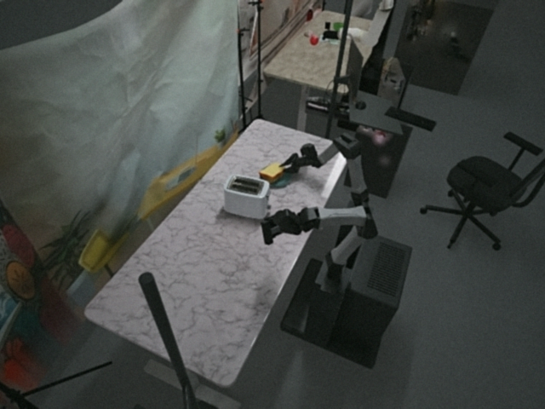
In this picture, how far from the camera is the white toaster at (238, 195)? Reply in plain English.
Looks like 1.86 metres.
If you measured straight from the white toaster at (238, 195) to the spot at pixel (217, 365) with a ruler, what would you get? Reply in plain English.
Roughly 0.78 metres in a straight line.
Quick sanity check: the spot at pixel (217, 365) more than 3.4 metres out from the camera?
no
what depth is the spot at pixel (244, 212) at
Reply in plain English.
1.93 metres, roughly.
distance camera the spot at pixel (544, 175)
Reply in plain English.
2.30 metres from the camera.
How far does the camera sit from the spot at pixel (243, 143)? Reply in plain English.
Looks like 2.40 metres.
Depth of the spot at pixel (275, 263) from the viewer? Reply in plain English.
1.78 metres from the camera.
